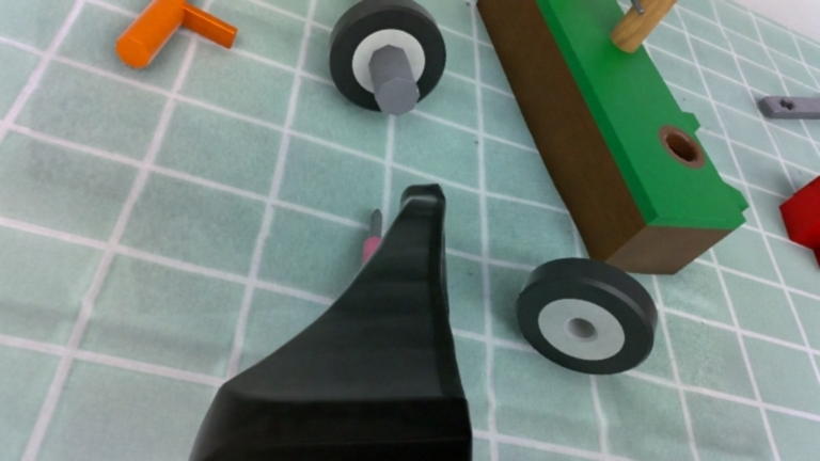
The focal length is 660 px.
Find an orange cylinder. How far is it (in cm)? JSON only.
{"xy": [151, 21], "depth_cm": 26.4}
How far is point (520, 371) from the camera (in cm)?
25.7
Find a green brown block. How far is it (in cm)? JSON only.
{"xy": [545, 53], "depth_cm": 34.0}
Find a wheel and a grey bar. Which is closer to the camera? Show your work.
Wheel: pixel (572, 314), depth ≈ 24.3 cm
Grey bar: pixel (784, 107), depth ≈ 49.5 cm
Depths: 24.3 < 49.5
Closer: wheel
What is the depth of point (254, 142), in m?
0.270
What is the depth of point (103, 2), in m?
0.281
